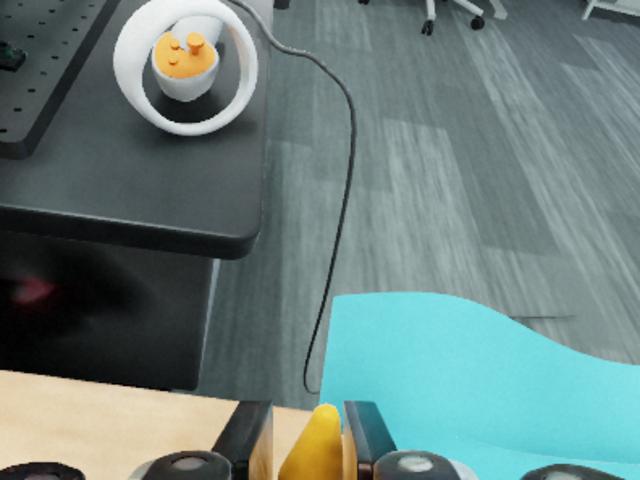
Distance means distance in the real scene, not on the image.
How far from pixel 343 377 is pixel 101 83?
0.38 metres

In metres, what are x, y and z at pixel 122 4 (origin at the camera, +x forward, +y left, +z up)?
(0.545, 0.192, 0.228)

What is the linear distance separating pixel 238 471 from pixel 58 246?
34.8cm

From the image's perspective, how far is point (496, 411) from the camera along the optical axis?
149 millimetres

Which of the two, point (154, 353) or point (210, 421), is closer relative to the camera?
point (210, 421)

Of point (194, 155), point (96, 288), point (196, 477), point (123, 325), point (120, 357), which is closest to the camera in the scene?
point (196, 477)

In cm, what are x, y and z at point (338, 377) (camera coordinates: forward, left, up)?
(13.6, -0.5, -3.4)

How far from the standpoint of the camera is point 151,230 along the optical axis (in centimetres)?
33.0

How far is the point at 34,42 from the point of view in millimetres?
429

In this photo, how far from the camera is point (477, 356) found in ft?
0.51

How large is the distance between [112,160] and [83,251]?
0.232ft

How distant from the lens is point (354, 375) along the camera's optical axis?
138 mm

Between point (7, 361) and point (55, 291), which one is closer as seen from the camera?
point (55, 291)

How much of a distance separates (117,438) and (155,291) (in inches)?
7.70

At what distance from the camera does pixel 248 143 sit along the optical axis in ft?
1.36

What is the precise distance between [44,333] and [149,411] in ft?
0.84

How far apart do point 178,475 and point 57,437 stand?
186mm

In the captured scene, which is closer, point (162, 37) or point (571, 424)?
point (571, 424)

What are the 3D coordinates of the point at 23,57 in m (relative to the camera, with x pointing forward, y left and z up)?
(0.404, 0.213, 0.131)

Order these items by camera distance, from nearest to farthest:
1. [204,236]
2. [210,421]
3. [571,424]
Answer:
1. [571,424]
2. [210,421]
3. [204,236]

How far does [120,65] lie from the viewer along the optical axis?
1.188ft

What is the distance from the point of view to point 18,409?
0.760ft

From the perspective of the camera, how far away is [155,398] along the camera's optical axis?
249mm
